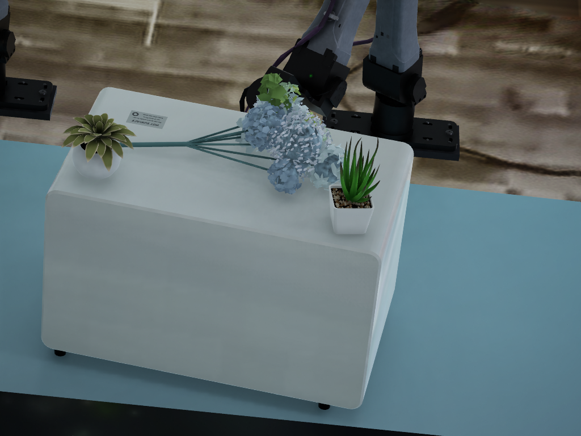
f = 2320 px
Estimate the camera's range to the green succulent seen at 100,145. Use a full sentence. The distance between the camera and the green succulent seen at 100,145 comes out to 2.86 meters.
Compute the depth of the green aloe plant seen at 349,217 in camera coordinates. Use a full sentence. Judging by eye, the green aloe plant seen at 349,217 is 2.84 meters from the camera.
please estimate depth for the spot at pixel 260,361
Use a full sentence. From where the picture was taken, the spot at pixel 260,361 is about 2.97 meters away.
Compute the depth of the spot at pixel 412,36 in camera coordinates. Use a full sentence. Relative to the camera, the spot at pixel 412,36 sits at a depth of 3.39 meters.
How much distance lies between the spot at pixel 441,134 and the green aloe plant seen at 349,217, point to point? Use a full sentence. Measured point to point, the spot at pixel 441,134 and the green aloe plant seen at 349,217 are 0.71 meters apart.
Is the spot at pixel 340,406 out past 2 meters from the camera? Return a boolean. True
